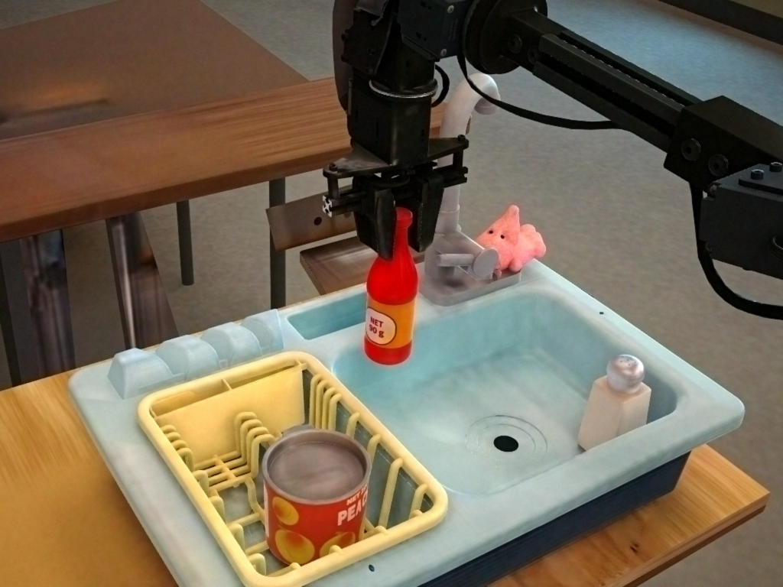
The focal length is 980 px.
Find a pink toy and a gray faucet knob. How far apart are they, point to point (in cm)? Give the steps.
Pink toy: pixel (507, 240), depth ≈ 78.4 cm
Gray faucet knob: pixel (485, 256), depth ≈ 73.4 cm
Gap in the image plane ≈ 2.7 cm
Depth gap = 78.4 - 73.4 = 5.0 cm
Straight-line distance = sqrt(gap in the image plane^2 + depth gap^2) = sqrt(2.7^2 + 5.0^2) = 5.7 cm
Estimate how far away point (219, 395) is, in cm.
64.9
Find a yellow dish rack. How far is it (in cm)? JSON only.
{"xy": [226, 397], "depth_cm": 65.2}
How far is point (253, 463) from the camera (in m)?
0.636
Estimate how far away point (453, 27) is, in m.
0.478
